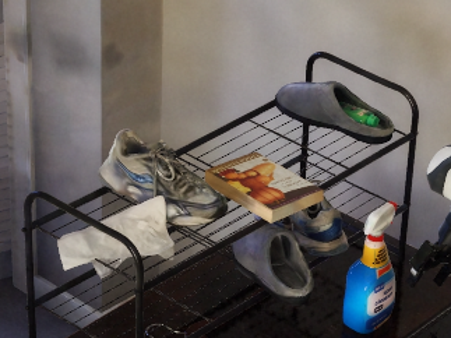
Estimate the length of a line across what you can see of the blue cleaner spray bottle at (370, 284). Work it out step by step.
Physical size ≈ 10.3 cm
Edges: (346, 282), (395, 288)
Size in the image = √((395 - 346)² + (288 - 282)²) = 49 px
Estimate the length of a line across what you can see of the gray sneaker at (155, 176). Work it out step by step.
Physical size ≈ 24.9 cm
Edges: (110, 149), (220, 215)
Size in the image = √((220 - 110)² + (215 - 149)²) = 128 px
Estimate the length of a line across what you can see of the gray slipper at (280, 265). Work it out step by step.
Physical size ≈ 10.9 cm
Edges: (252, 280), (302, 255)
Size in the image = √((302 - 252)² + (280 - 255)²) = 56 px
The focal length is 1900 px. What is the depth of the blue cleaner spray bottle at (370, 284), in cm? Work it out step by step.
Distance from the camera = focal length × physical size / size in the image = 1900 × 10.3 / 49 = 399.4 cm
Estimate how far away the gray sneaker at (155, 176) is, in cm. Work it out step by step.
Distance from the camera = focal length × physical size / size in the image = 1900 × 24.9 / 128 = 369.6 cm
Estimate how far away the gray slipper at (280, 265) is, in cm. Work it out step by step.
Distance from the camera = focal length × physical size / size in the image = 1900 × 10.9 / 56 = 369.8 cm
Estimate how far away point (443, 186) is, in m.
3.57
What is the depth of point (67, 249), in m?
3.44
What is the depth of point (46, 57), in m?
4.73
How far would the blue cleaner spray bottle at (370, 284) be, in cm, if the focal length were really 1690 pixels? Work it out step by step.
Distance from the camera = focal length × physical size / size in the image = 1690 × 10.3 / 49 = 355.2 cm
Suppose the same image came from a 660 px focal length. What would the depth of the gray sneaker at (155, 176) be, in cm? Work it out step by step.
Distance from the camera = focal length × physical size / size in the image = 660 × 24.9 / 128 = 128.4 cm
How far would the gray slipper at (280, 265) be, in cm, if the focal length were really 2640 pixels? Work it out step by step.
Distance from the camera = focal length × physical size / size in the image = 2640 × 10.9 / 56 = 513.9 cm
